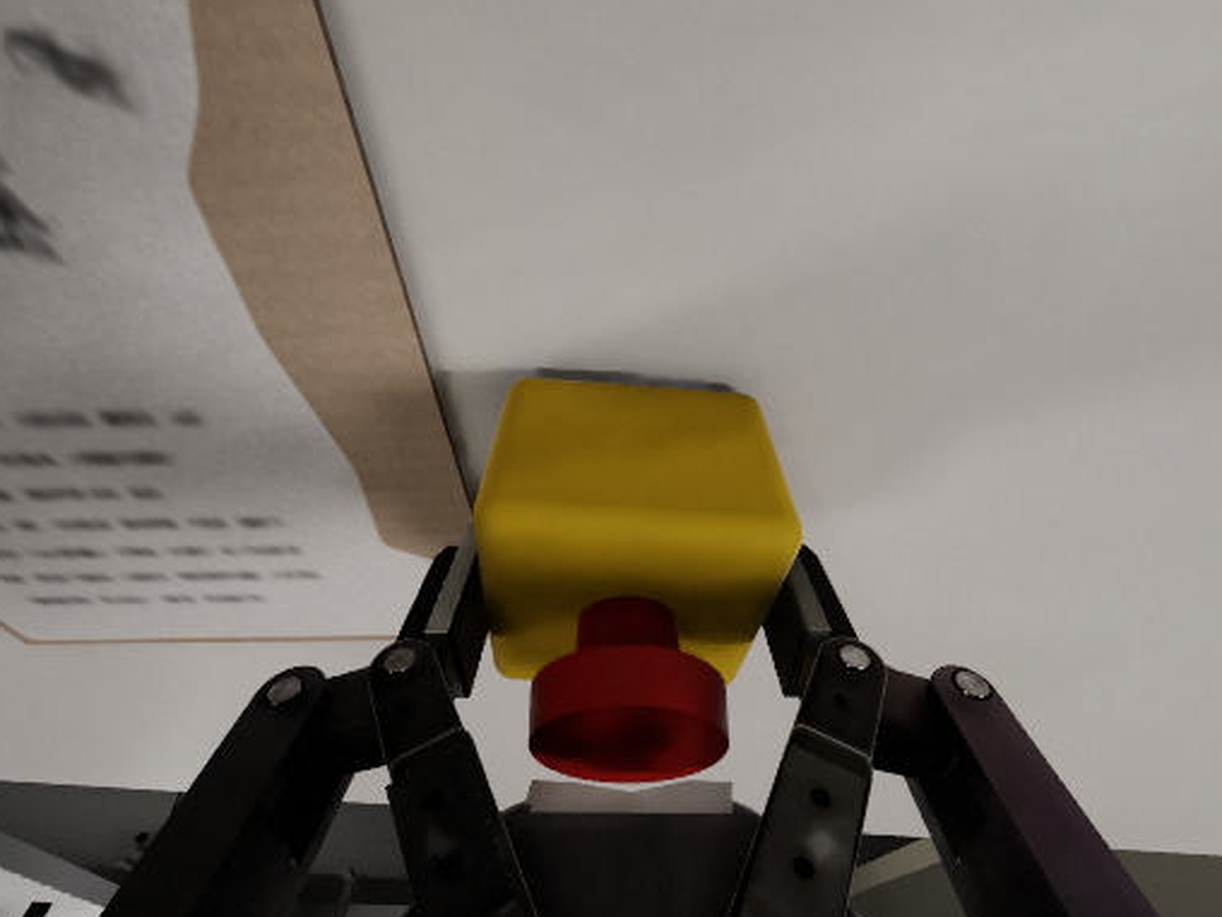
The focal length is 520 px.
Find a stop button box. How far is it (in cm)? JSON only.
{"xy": [600, 598], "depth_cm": 11.7}
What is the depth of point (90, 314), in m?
0.13
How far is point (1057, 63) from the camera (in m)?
0.10
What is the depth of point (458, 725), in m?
0.09
